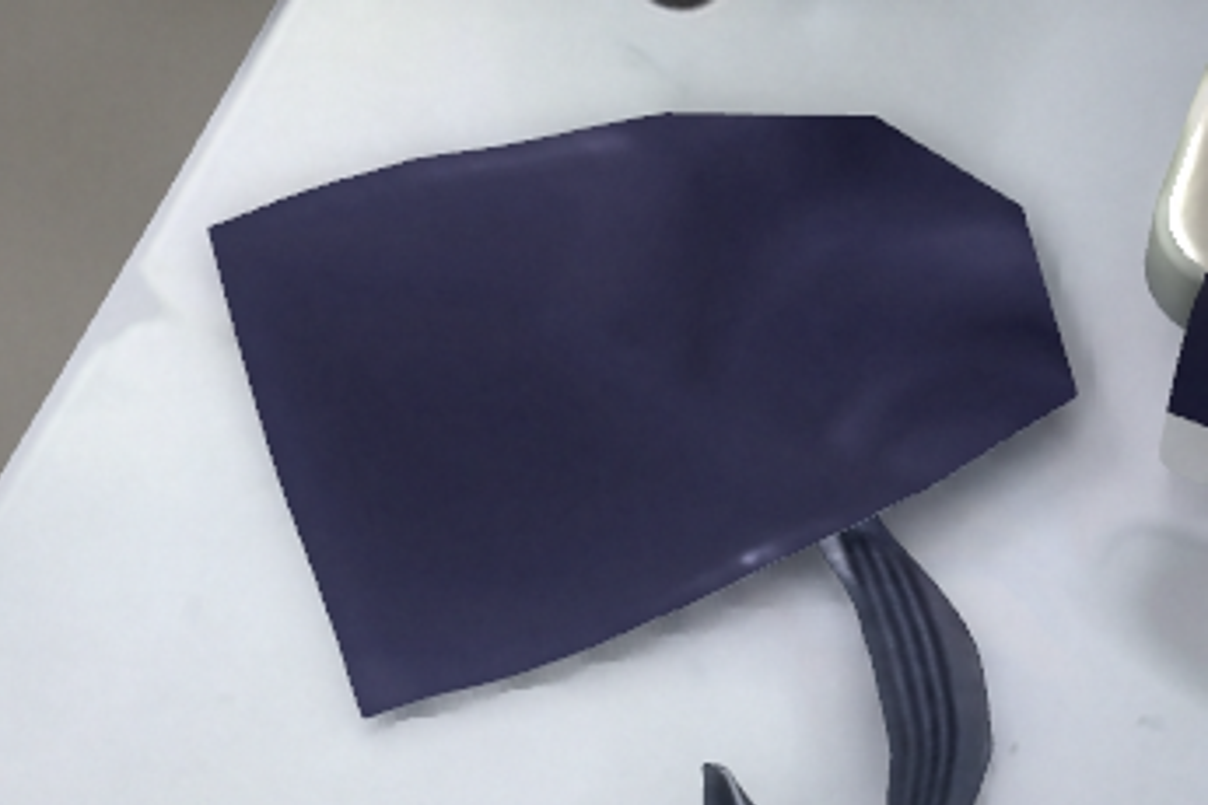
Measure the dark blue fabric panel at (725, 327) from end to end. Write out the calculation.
Real size ~ 17.9 cm
Edge pixels: (277, 477), (1028, 227)
Size in the image = sqrt((1028 - 277)**2 + (477 - 227)**2) = 792 px
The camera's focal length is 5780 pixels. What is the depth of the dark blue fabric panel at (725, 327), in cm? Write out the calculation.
Distance = focal length * real size / size in the image = 5780 * 17.9 / 792 = 130.6 cm
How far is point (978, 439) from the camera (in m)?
1.262
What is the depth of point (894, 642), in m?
1.243
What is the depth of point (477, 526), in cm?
126.7
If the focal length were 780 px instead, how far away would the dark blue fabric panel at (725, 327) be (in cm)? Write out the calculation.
Distance = focal length * real size / size in the image = 780 * 17.9 / 792 = 17.6 cm
